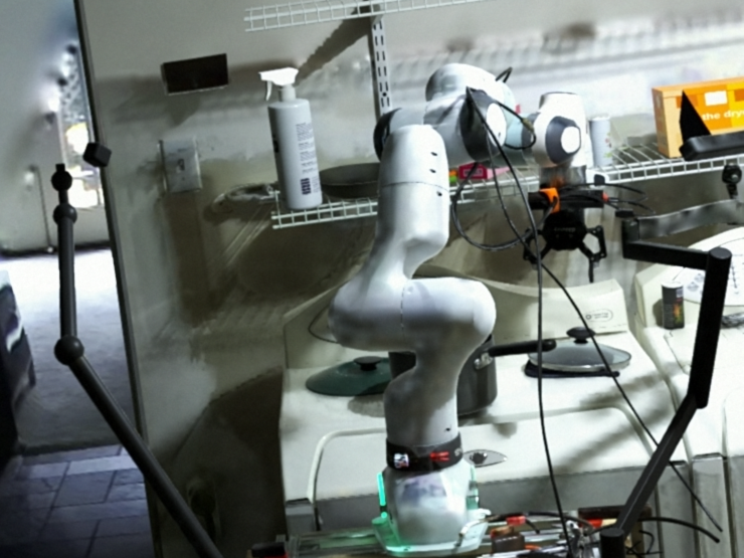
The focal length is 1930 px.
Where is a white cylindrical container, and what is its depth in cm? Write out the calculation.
Pixel: (597, 126)
Edges: (599, 119), (602, 164)
Apparent size = √((602 − 599)² + (164 − 119)²) = 45 px
Actual size ≈ 8.9 cm
Depth = focal length × actual size ÷ apparent size = 1930 × 8.9 ÷ 45 = 381.7 cm
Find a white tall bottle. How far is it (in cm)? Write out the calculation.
Pixel: (290, 134)
Edges: (287, 101), (303, 210)
Apparent size = √((303 − 287)² + (210 − 101)²) = 110 px
Actual size ≈ 21.2 cm
Depth = focal length × actual size ÷ apparent size = 1930 × 21.2 ÷ 110 = 372.0 cm
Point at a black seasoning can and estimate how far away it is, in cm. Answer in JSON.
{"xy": [670, 289], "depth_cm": 366.6}
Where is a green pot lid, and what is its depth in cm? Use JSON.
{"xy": [343, 380], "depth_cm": 359.7}
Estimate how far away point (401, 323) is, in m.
2.91
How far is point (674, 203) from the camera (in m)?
4.06
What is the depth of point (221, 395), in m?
4.16
